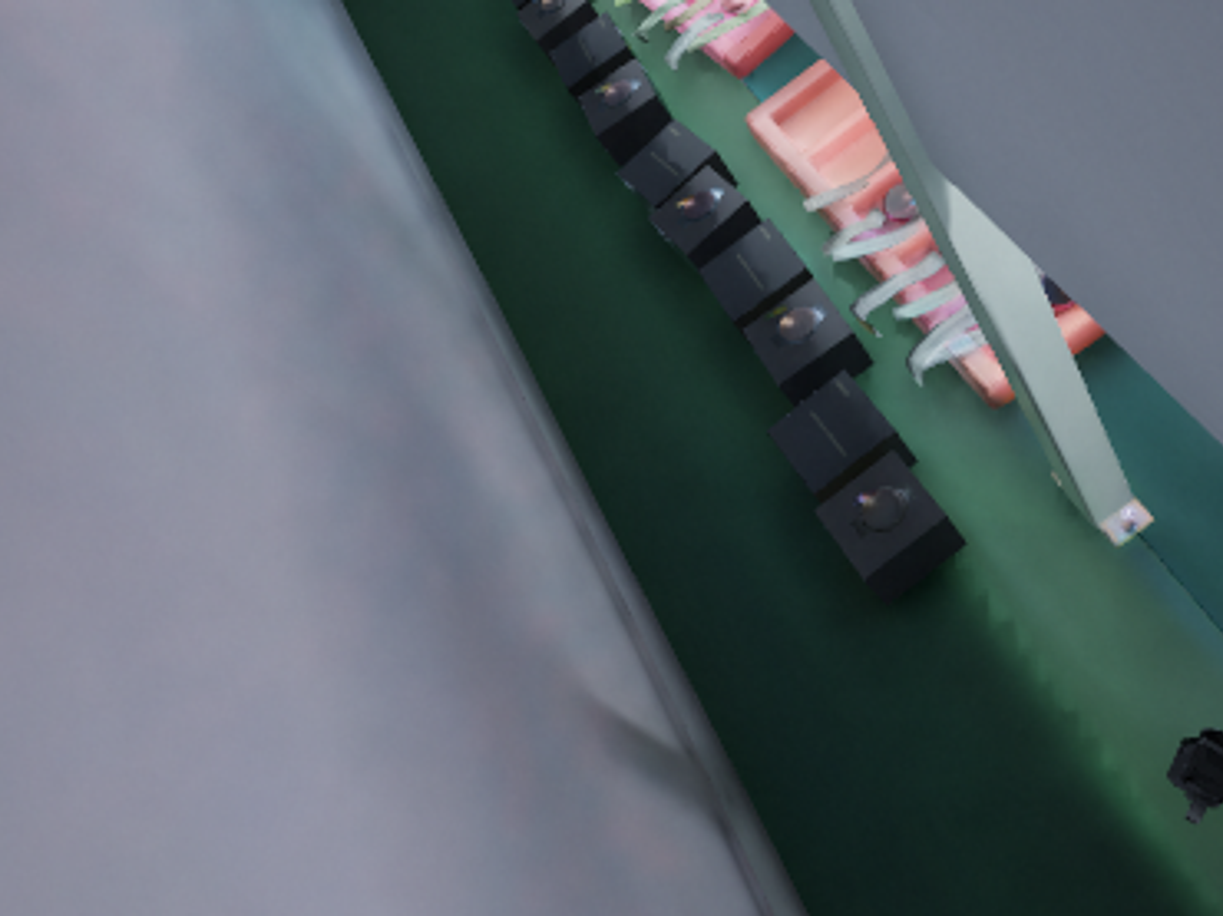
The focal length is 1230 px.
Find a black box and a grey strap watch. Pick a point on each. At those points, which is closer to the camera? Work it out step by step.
Black box: at (603, 54), depth ≈ 158.8 cm
Grey strap watch: at (877, 295), depth ≈ 122.8 cm
Depths: 122.8 < 158.8
Answer: grey strap watch
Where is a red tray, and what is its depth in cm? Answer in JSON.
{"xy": [745, 47], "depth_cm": 151.6}
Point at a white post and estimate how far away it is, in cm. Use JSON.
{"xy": [1013, 295], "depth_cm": 79.9}
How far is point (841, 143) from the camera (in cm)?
137.5
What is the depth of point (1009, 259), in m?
0.78
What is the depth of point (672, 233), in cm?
137.1
